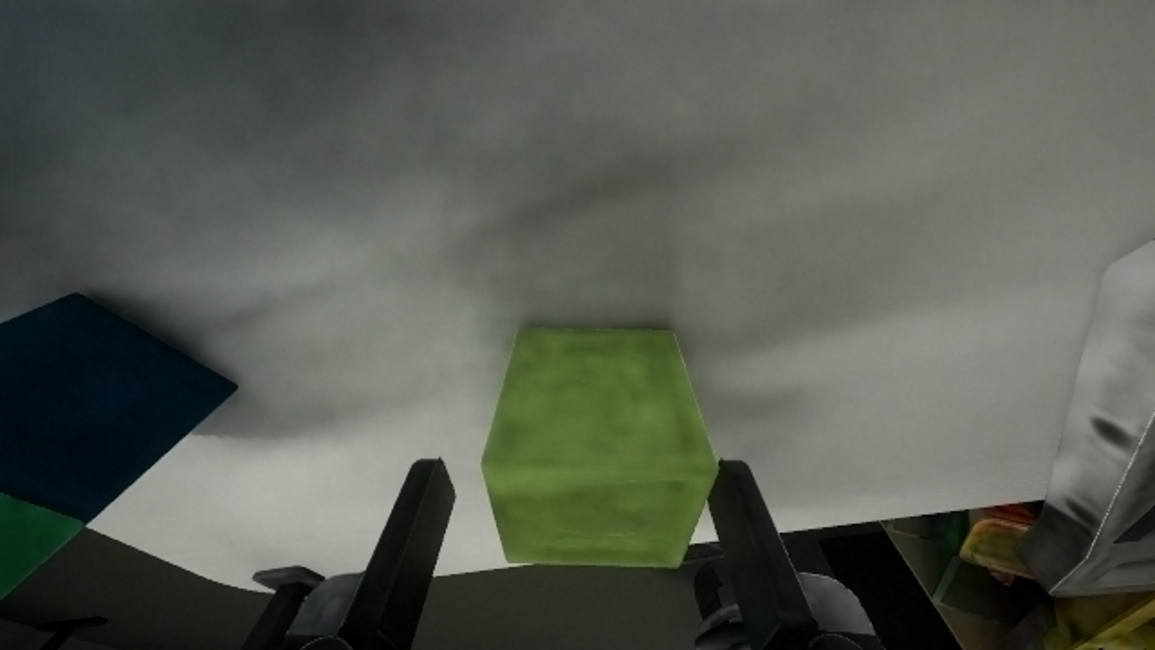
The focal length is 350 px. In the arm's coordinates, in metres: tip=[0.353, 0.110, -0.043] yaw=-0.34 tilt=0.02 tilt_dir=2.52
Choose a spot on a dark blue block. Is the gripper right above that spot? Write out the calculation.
Dark blue block: pixel (85, 394)
Going straight down, the gripper lands at: (580, 378)
Error right in the image: about -0.152 m
Error up in the image: about 0.015 m (measured parallel to the ground, though from here the point appears below the landing spot)
Image right, in the arm's axes = (cos(yaw), sin(yaw)) = (cos(-0.34), sin(-0.34)) = (0.943, -0.333)
Image up, in the arm's axes = (-sin(yaw), cos(yaw)) = (0.333, 0.943)
Move = error right * image right + error up * image up = -0.152 * (0.943, -0.333) + 0.015 * (0.333, 0.943) = (-0.138, 0.065) m
Goal = tip + move = (0.353, 0.110) + (-0.138, 0.065) = (0.215, 0.175) m
Length of the move = sqrt((-0.138)^2 + 0.065^2) = 0.153 m
Lined up (within 0.02 m)? 0.153 >= 0.02, so no
